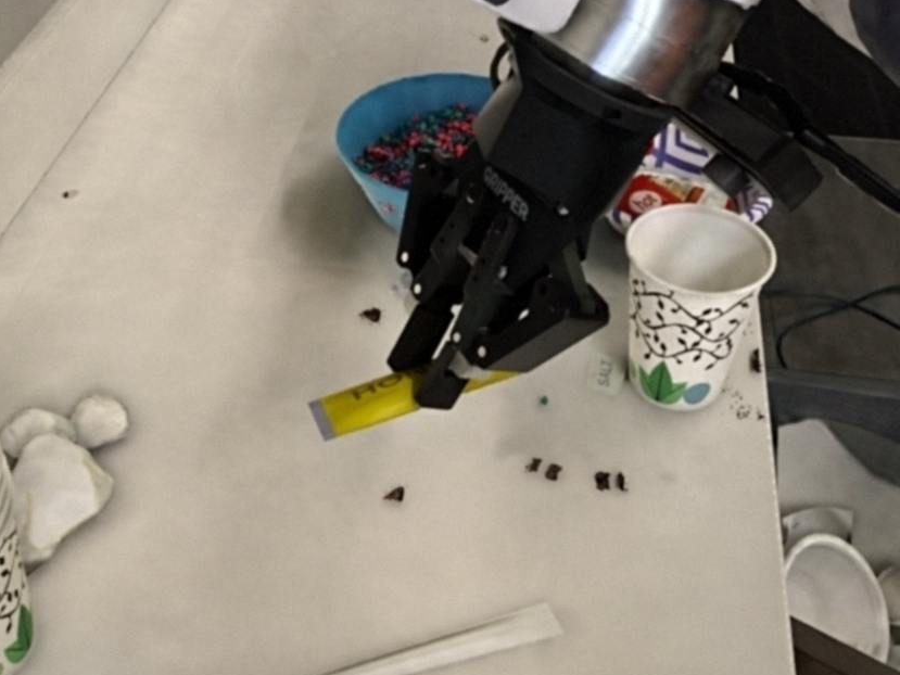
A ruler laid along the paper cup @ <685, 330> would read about thirteen centimetres.
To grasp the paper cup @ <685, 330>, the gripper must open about seven centimetres.
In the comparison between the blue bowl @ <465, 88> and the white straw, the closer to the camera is the white straw.
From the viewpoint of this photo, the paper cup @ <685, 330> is sixty-eight centimetres away.
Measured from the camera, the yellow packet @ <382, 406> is fifty-four centimetres away.
